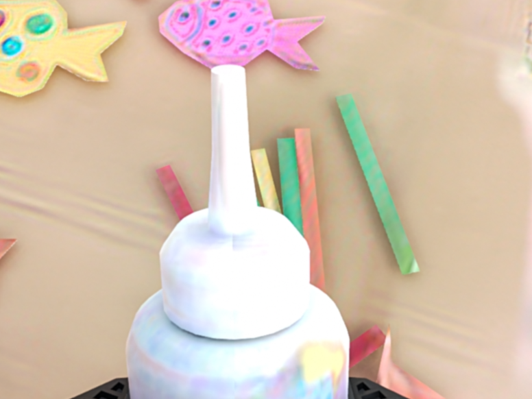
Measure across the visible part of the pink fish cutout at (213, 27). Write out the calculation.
Real size ≈ 5.3 cm
Opposite edges: (159, 26), (313, 29)
Size in pixels = √((313 − 159)² + (29 − 26)²) = 154 px
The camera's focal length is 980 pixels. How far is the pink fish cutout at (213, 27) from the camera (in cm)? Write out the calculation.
Distance = focal length × real size / size in pixels = 980 × 5.3 / 154 = 33.7 cm
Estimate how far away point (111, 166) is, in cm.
31.4
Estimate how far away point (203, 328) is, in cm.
15.7
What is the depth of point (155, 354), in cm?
16.0
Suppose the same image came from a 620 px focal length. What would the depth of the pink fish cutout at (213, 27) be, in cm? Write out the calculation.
Distance = focal length × real size / size in pixels = 620 × 5.3 / 154 = 21.3 cm
